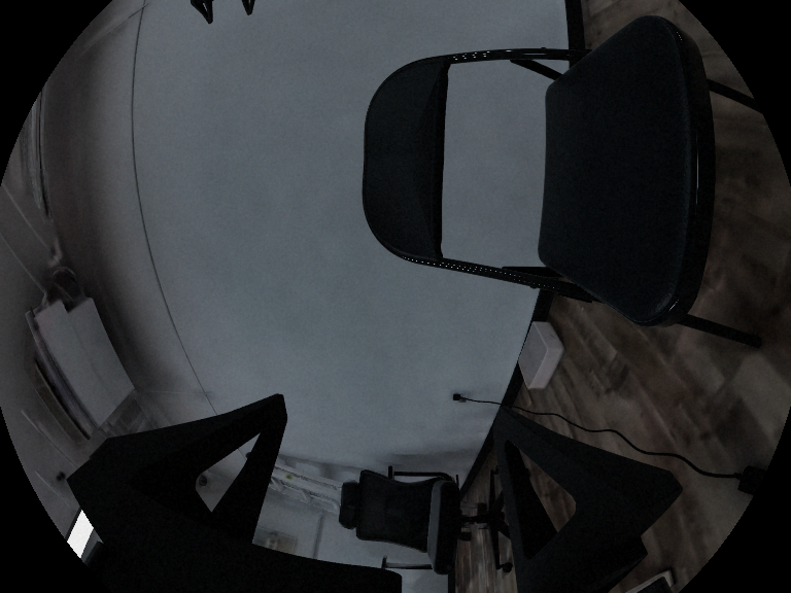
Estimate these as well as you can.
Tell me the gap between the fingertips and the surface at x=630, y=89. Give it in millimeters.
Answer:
422 mm
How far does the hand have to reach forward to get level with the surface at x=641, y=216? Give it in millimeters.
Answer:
159 mm
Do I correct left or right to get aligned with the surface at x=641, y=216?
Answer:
right
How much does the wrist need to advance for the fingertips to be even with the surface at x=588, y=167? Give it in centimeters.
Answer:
28 cm
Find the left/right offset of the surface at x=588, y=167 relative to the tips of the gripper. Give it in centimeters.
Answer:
28 cm right
